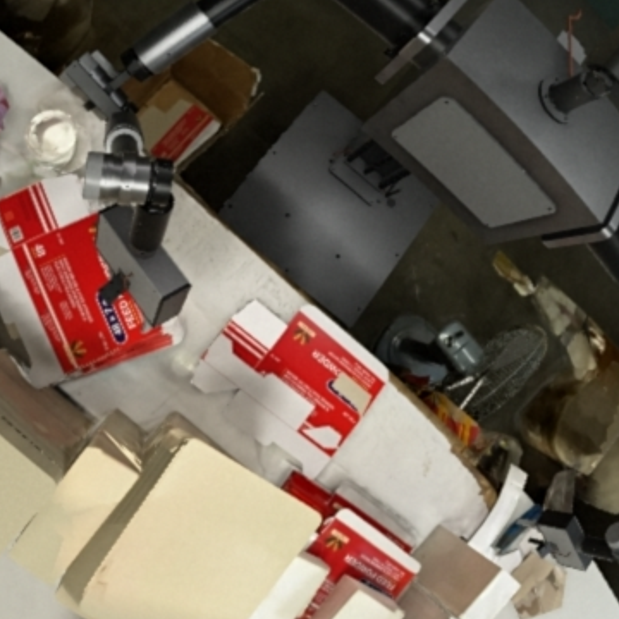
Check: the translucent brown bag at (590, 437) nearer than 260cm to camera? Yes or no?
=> yes
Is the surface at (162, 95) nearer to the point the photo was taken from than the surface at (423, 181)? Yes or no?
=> no
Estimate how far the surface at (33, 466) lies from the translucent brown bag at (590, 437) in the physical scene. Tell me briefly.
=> roughly 192.7cm
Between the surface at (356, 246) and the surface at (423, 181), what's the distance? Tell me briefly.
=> 72.1cm
